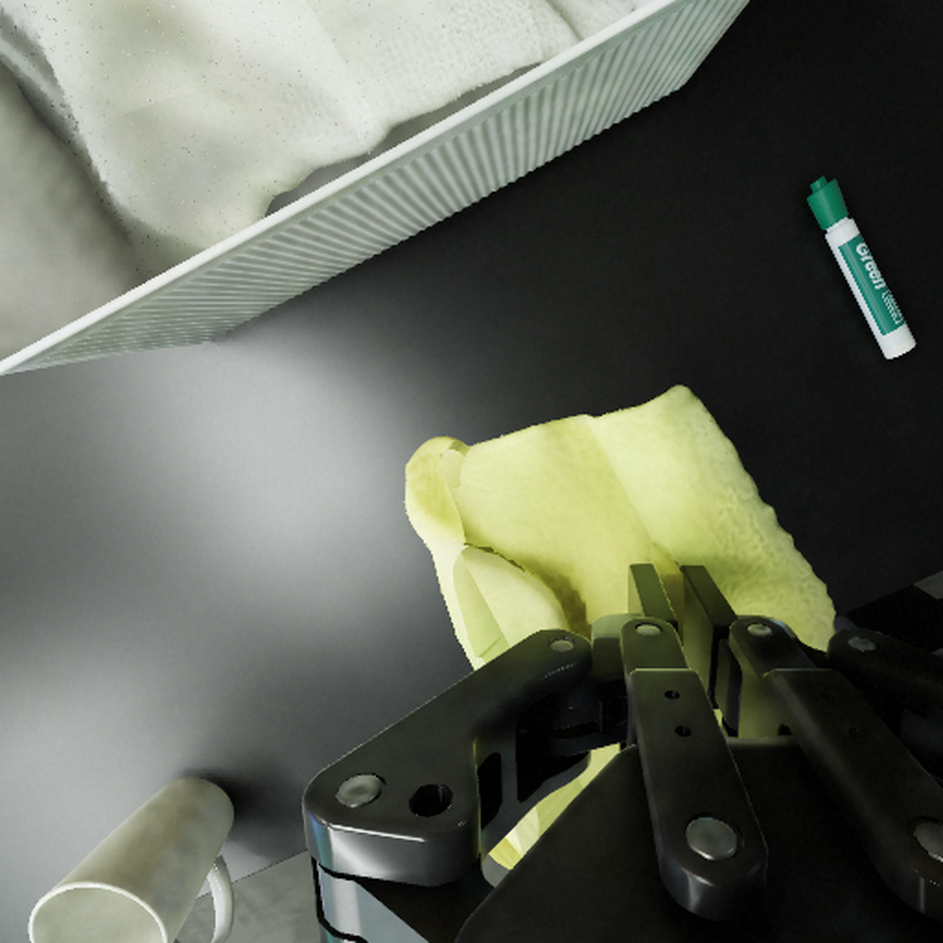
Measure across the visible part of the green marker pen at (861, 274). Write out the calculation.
True span ≈ 9.3 cm
Edges: (836, 223), (902, 354)
Span in the image = √((902 − 836)² + (354 − 223)²) = 147 px
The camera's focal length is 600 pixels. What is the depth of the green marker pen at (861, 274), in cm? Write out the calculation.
Depth = focal length × true span ÷ span in the image = 600 × 9.3 ÷ 147 = 38.0 cm
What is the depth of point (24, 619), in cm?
43.6
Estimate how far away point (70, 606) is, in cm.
43.4
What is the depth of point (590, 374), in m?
0.403
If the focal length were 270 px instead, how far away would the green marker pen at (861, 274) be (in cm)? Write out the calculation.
Depth = focal length × true span ÷ span in the image = 270 × 9.3 ÷ 147 = 17.1 cm
